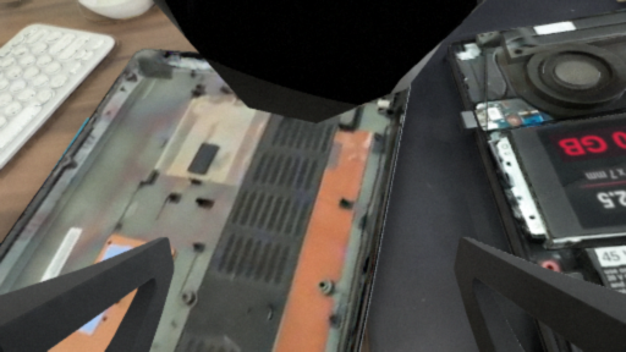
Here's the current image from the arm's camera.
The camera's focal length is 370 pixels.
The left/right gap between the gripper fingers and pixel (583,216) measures 5 inches right.
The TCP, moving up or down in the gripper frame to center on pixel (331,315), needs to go 3 inches down.
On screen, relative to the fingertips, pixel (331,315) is lower.
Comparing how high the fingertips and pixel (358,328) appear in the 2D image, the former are higher.
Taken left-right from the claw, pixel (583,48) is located 7 inches right.
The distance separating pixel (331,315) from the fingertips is 3 inches.
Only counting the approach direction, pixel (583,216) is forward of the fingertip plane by 2 inches.
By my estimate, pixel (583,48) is 10 inches from the camera.
